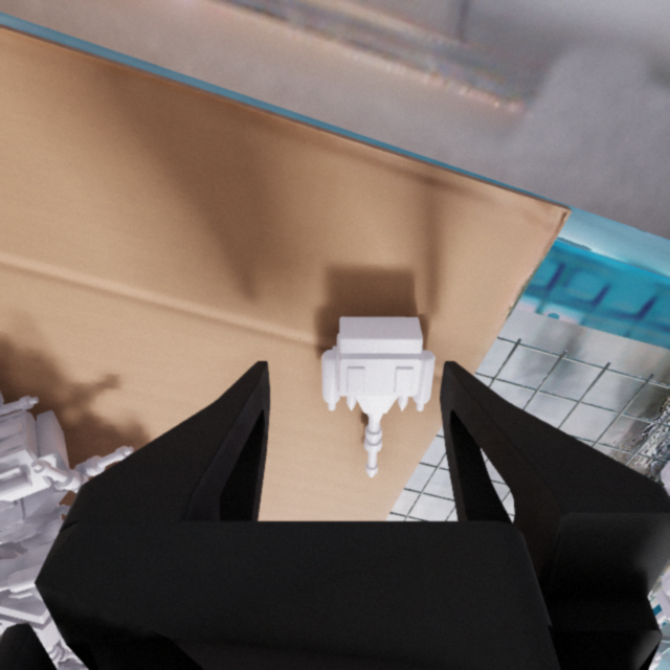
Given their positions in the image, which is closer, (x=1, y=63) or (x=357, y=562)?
(x=357, y=562)

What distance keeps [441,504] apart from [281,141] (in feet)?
0.743

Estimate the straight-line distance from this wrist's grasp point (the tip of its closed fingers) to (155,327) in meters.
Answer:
0.066

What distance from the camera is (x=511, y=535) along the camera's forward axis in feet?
0.268

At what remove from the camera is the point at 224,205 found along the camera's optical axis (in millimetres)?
152

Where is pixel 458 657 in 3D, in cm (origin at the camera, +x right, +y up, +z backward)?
(1.5, -3.9, -6.8)

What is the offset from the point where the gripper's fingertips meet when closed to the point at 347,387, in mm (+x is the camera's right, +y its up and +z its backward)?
(-2, -3, -1)

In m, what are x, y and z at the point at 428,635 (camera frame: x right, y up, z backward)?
(0.012, -0.038, -0.071)

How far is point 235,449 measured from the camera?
0.117 metres

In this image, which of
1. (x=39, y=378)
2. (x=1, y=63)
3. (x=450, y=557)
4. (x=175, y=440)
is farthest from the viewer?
(x=39, y=378)

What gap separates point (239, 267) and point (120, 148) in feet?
0.143

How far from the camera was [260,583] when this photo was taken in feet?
0.256

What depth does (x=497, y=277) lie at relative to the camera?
0.161m

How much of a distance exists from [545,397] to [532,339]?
0.115ft

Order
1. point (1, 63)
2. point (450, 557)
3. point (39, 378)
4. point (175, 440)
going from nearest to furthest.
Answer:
point (450, 557) → point (175, 440) → point (1, 63) → point (39, 378)

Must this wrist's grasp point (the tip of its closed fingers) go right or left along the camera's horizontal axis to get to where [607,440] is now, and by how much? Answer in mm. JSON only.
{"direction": "right", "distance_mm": 128}

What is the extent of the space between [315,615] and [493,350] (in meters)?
0.189

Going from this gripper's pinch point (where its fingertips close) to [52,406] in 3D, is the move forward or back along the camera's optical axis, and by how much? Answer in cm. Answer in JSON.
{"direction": "forward", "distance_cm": 3.3}

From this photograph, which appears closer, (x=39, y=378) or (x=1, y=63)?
(x=1, y=63)

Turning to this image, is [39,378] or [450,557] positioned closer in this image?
[450,557]

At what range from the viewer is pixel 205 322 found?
0.573 ft

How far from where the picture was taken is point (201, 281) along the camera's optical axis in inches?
6.54

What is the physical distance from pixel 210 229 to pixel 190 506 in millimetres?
90

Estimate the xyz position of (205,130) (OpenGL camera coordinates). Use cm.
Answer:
(-3.3, 5.2, -14.1)

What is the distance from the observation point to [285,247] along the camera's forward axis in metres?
0.158

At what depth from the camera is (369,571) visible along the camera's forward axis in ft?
0.258

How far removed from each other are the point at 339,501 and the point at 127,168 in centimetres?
14.6
